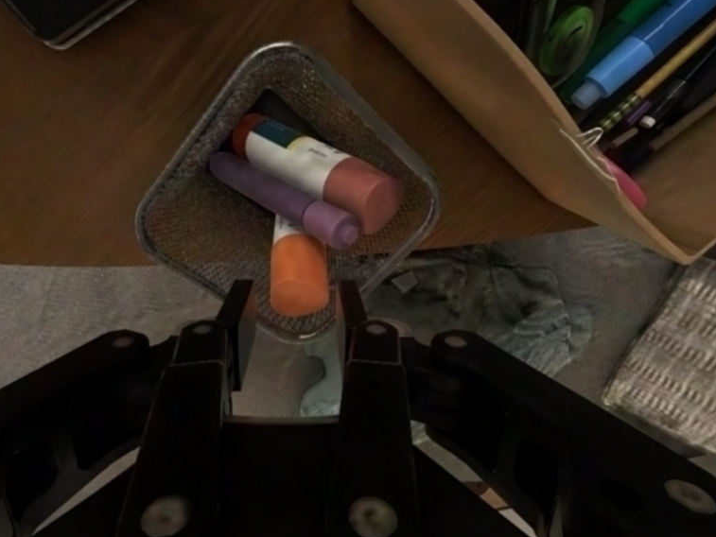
Does the blue highlighter at x=622, y=57 lie beyond 40cm of the camera?
Answer:
no
Compare the depth of the mesh pencil cup at x=236, y=83 and the surface at x=577, y=422. Which is farther?
Answer:
mesh pencil cup at x=236, y=83
I'd like the distance from the camera to the pink capped glue at x=287, y=148. (in cm)
Answer:
19.9
Check whether the distance from the camera to the surface at x=444, y=20 is below 32cm.
Answer:
yes
Tell me whether the correction tape dispenser at x=551, y=18 is closer to the camera than the surface at x=136, y=146.
Answer:
yes
For the surface at x=183, y=435 and the surface at x=327, y=359, whose distance to the camera is larger?
Answer:
surface at x=327, y=359
